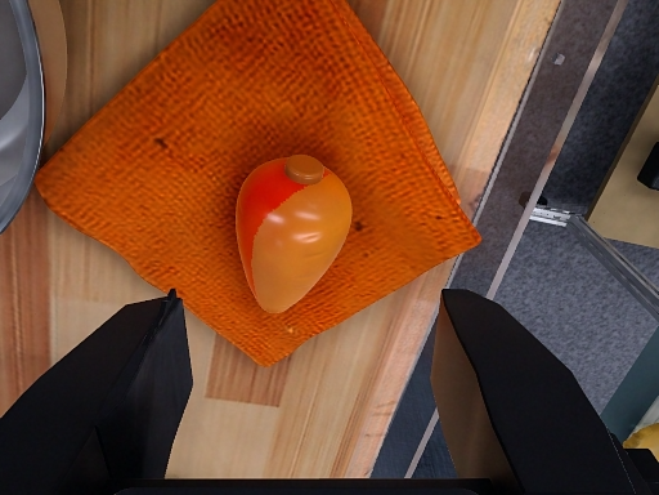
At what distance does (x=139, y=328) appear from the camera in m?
0.09

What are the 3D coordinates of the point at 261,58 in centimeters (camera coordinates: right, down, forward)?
(-1.8, -5.1, 14.2)

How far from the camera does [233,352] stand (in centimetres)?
20.4

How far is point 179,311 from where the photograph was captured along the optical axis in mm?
102

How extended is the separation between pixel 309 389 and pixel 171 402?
0.402 feet

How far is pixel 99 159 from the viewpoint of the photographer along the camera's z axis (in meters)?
0.15

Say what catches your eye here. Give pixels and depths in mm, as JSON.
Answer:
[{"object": "orange carrot", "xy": [300, 200], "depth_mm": 134}]

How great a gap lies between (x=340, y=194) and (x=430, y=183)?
0.103ft

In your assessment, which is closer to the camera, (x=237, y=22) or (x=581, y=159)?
(x=237, y=22)

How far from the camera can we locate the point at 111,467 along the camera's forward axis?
74 mm

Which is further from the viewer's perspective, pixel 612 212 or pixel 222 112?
pixel 612 212

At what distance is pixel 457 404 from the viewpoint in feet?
0.30

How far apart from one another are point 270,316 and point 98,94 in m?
0.09

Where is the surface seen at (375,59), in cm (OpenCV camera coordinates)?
(1.3, -5.3, 14.9)

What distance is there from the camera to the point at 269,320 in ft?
0.61

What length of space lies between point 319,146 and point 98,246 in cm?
8.6

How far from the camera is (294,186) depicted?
135 millimetres

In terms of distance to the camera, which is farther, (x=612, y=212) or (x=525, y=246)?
(x=525, y=246)
